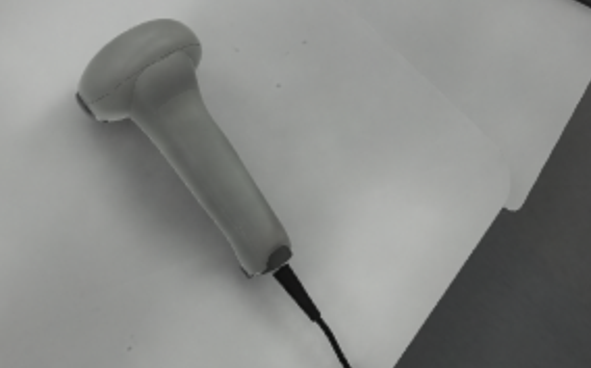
Question: What distance separates the surface at (1, 294) from the barcode scanner @ (161, 88)?
Answer: Approx. 5.8 inches

Question: What's the camera's distance to the barcode scanner @ (161, 88)?
Answer: Approx. 6.3 inches

Question: How much distance separates the camera from the surface at (46, 267)?
Answer: Approx. 7.2 inches

Question: From the camera, how far is the surface at (15, 225)?
Answer: Approx. 7.2 inches

Question: Give the depth of the surface at (115, 306) relative to the camera.
Answer: Approx. 7.4 inches

Question: What is the depth value of the surface at (257, 300)?
Answer: Approx. 8.6 inches

Question: Report the point-to-point distance between the surface at (257, 300) and the surface at (15, 225).
Answer: Approx. 5.9 inches

Question: what depth is the surface at (311, 86) at
Answer: Approx. 11.0 inches

